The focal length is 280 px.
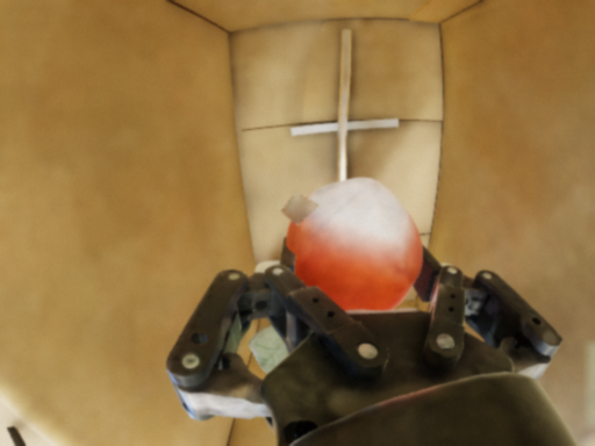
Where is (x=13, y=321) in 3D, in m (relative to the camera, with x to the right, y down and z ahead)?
(-0.081, 0.028, 0.045)

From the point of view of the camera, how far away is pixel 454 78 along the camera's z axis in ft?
0.62

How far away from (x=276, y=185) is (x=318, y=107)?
0.09 m

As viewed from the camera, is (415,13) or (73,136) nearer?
(73,136)

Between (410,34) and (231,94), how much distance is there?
0.18 meters

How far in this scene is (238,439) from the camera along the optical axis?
7.43 inches

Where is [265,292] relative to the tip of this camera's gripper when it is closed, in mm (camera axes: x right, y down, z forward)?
(-46, 13, -59)

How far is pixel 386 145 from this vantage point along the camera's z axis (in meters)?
0.25

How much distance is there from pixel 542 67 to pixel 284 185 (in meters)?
0.24

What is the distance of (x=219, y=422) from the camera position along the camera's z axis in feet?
0.58

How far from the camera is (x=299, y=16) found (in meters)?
0.19

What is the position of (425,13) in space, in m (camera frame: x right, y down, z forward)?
(0.106, -0.173, 0.163)

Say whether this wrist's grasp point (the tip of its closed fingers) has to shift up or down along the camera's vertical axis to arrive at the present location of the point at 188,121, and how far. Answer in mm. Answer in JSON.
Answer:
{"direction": "up", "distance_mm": 80}

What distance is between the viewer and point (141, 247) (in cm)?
11.5

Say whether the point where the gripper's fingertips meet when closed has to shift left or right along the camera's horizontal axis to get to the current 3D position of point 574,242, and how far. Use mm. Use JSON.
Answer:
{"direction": "right", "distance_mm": 91}

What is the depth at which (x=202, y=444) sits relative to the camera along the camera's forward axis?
0.14 meters

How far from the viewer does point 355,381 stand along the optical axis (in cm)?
6.6

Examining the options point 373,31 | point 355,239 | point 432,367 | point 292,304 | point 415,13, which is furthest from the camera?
point 373,31

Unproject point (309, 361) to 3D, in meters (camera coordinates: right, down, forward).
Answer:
(0.004, 0.040, 0.073)

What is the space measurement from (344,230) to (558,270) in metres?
0.11

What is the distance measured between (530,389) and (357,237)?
0.10 meters

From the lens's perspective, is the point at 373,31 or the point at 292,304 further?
the point at 373,31

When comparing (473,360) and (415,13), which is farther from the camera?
(415,13)

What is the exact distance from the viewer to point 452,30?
0.17m

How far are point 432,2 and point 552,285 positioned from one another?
197mm

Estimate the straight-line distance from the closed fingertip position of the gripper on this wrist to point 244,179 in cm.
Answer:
15.1

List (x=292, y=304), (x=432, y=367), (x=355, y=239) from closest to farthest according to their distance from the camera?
(x=432, y=367) < (x=292, y=304) < (x=355, y=239)
